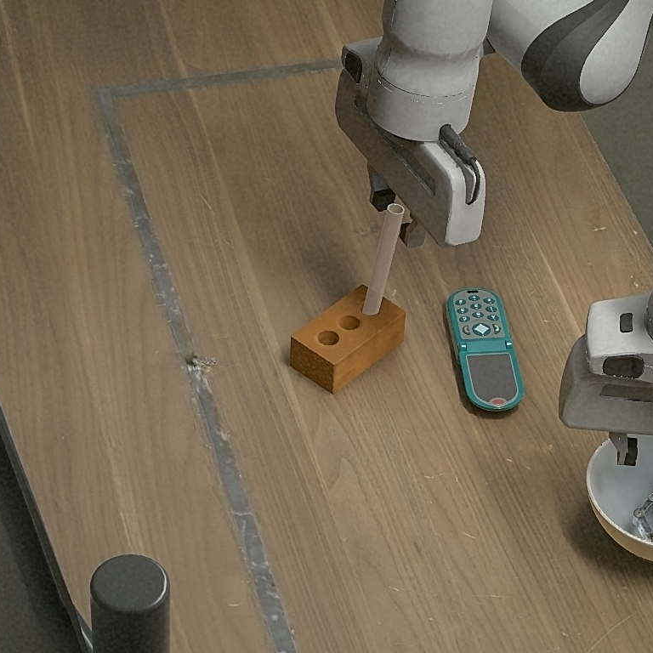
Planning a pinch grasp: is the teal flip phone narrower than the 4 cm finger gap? No
